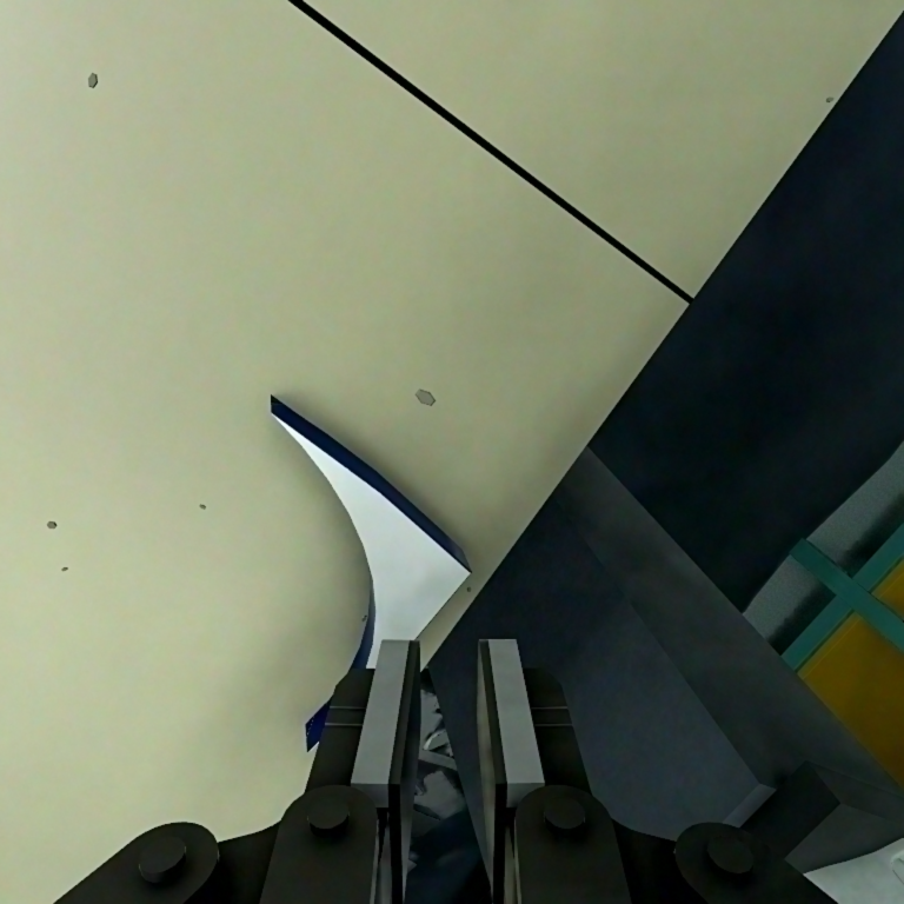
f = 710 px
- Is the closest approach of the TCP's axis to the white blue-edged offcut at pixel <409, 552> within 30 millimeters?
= yes
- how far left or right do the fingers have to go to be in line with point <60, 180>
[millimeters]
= 64 left
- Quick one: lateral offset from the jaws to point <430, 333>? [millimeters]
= 4 left
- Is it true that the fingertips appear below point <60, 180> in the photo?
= yes
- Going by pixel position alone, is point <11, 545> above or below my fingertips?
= above
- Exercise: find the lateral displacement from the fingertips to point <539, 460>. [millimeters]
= 21 right
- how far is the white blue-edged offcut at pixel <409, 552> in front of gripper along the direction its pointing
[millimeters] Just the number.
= 33
